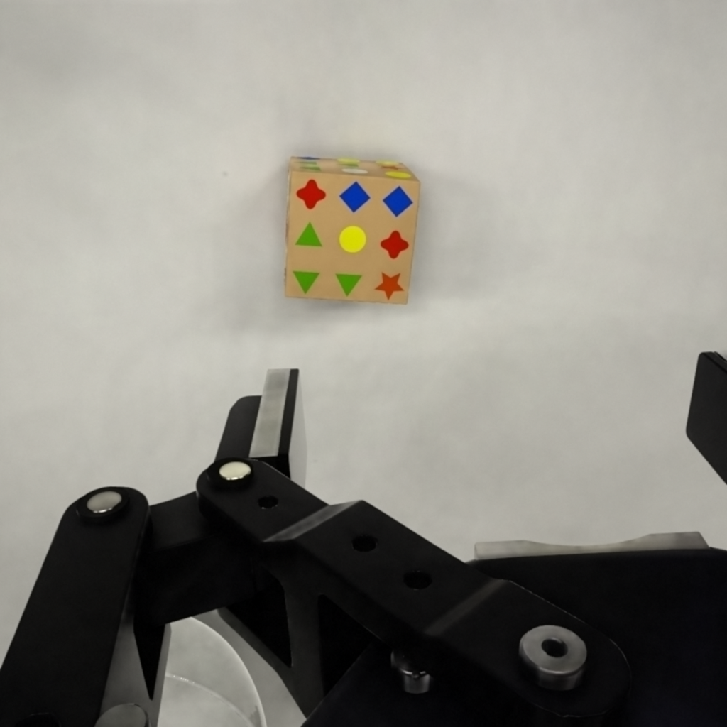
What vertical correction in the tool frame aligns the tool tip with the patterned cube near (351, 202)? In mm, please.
up by 12 mm
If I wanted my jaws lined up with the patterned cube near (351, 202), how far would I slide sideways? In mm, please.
left by 29 mm
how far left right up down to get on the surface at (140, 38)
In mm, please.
left by 119 mm / up by 73 mm
